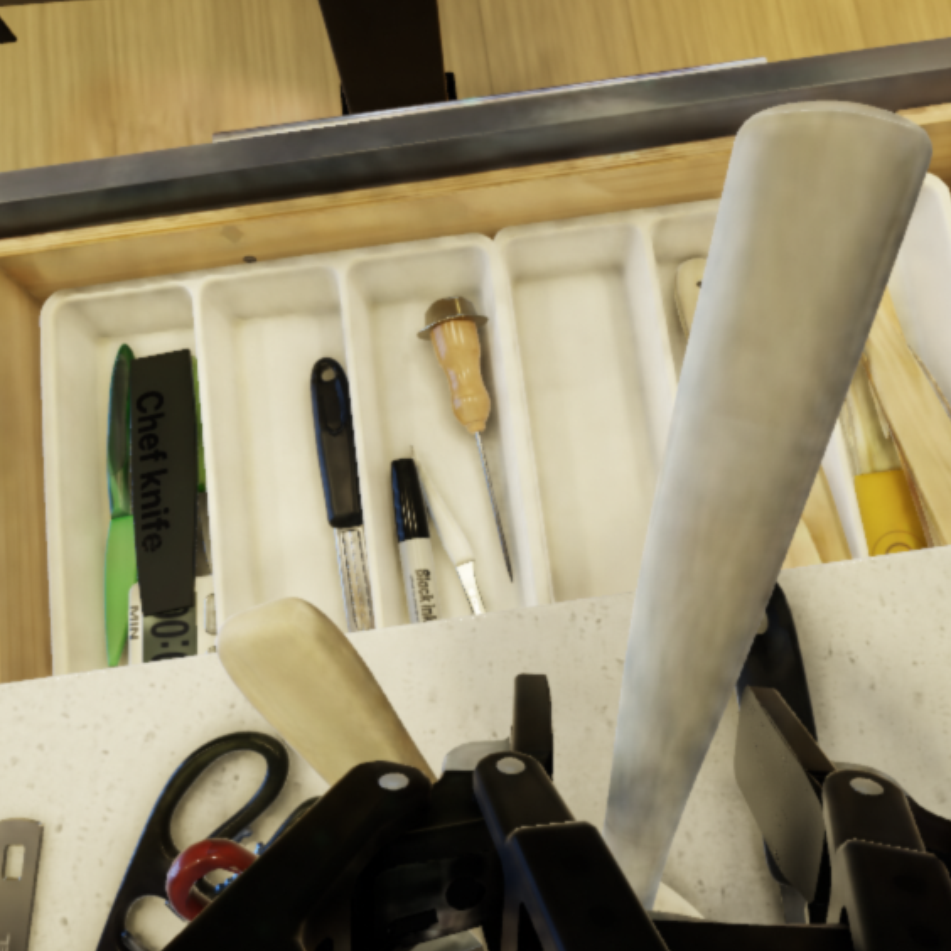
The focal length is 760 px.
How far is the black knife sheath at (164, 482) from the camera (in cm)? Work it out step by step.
Physical size ≈ 17.1 cm
Opposite edges: (161, 354), (169, 612)
Size in the image = √((169 − 161)² + (612 − 354)²) = 258 px
Depth = focal length × physical size / size in the image = 760 × 17.1 / 258 = 50.4 cm
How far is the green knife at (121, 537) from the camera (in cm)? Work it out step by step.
Physical size ≈ 20.2 cm
Opposite edges: (121, 344), (121, 652)
Size in the image = 652 − 344 = 308 px
Depth = focal length × physical size / size in the image = 760 × 20.2 / 308 = 49.8 cm
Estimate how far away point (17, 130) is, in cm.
139.1
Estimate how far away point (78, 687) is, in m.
0.321
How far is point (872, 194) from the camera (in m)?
0.077
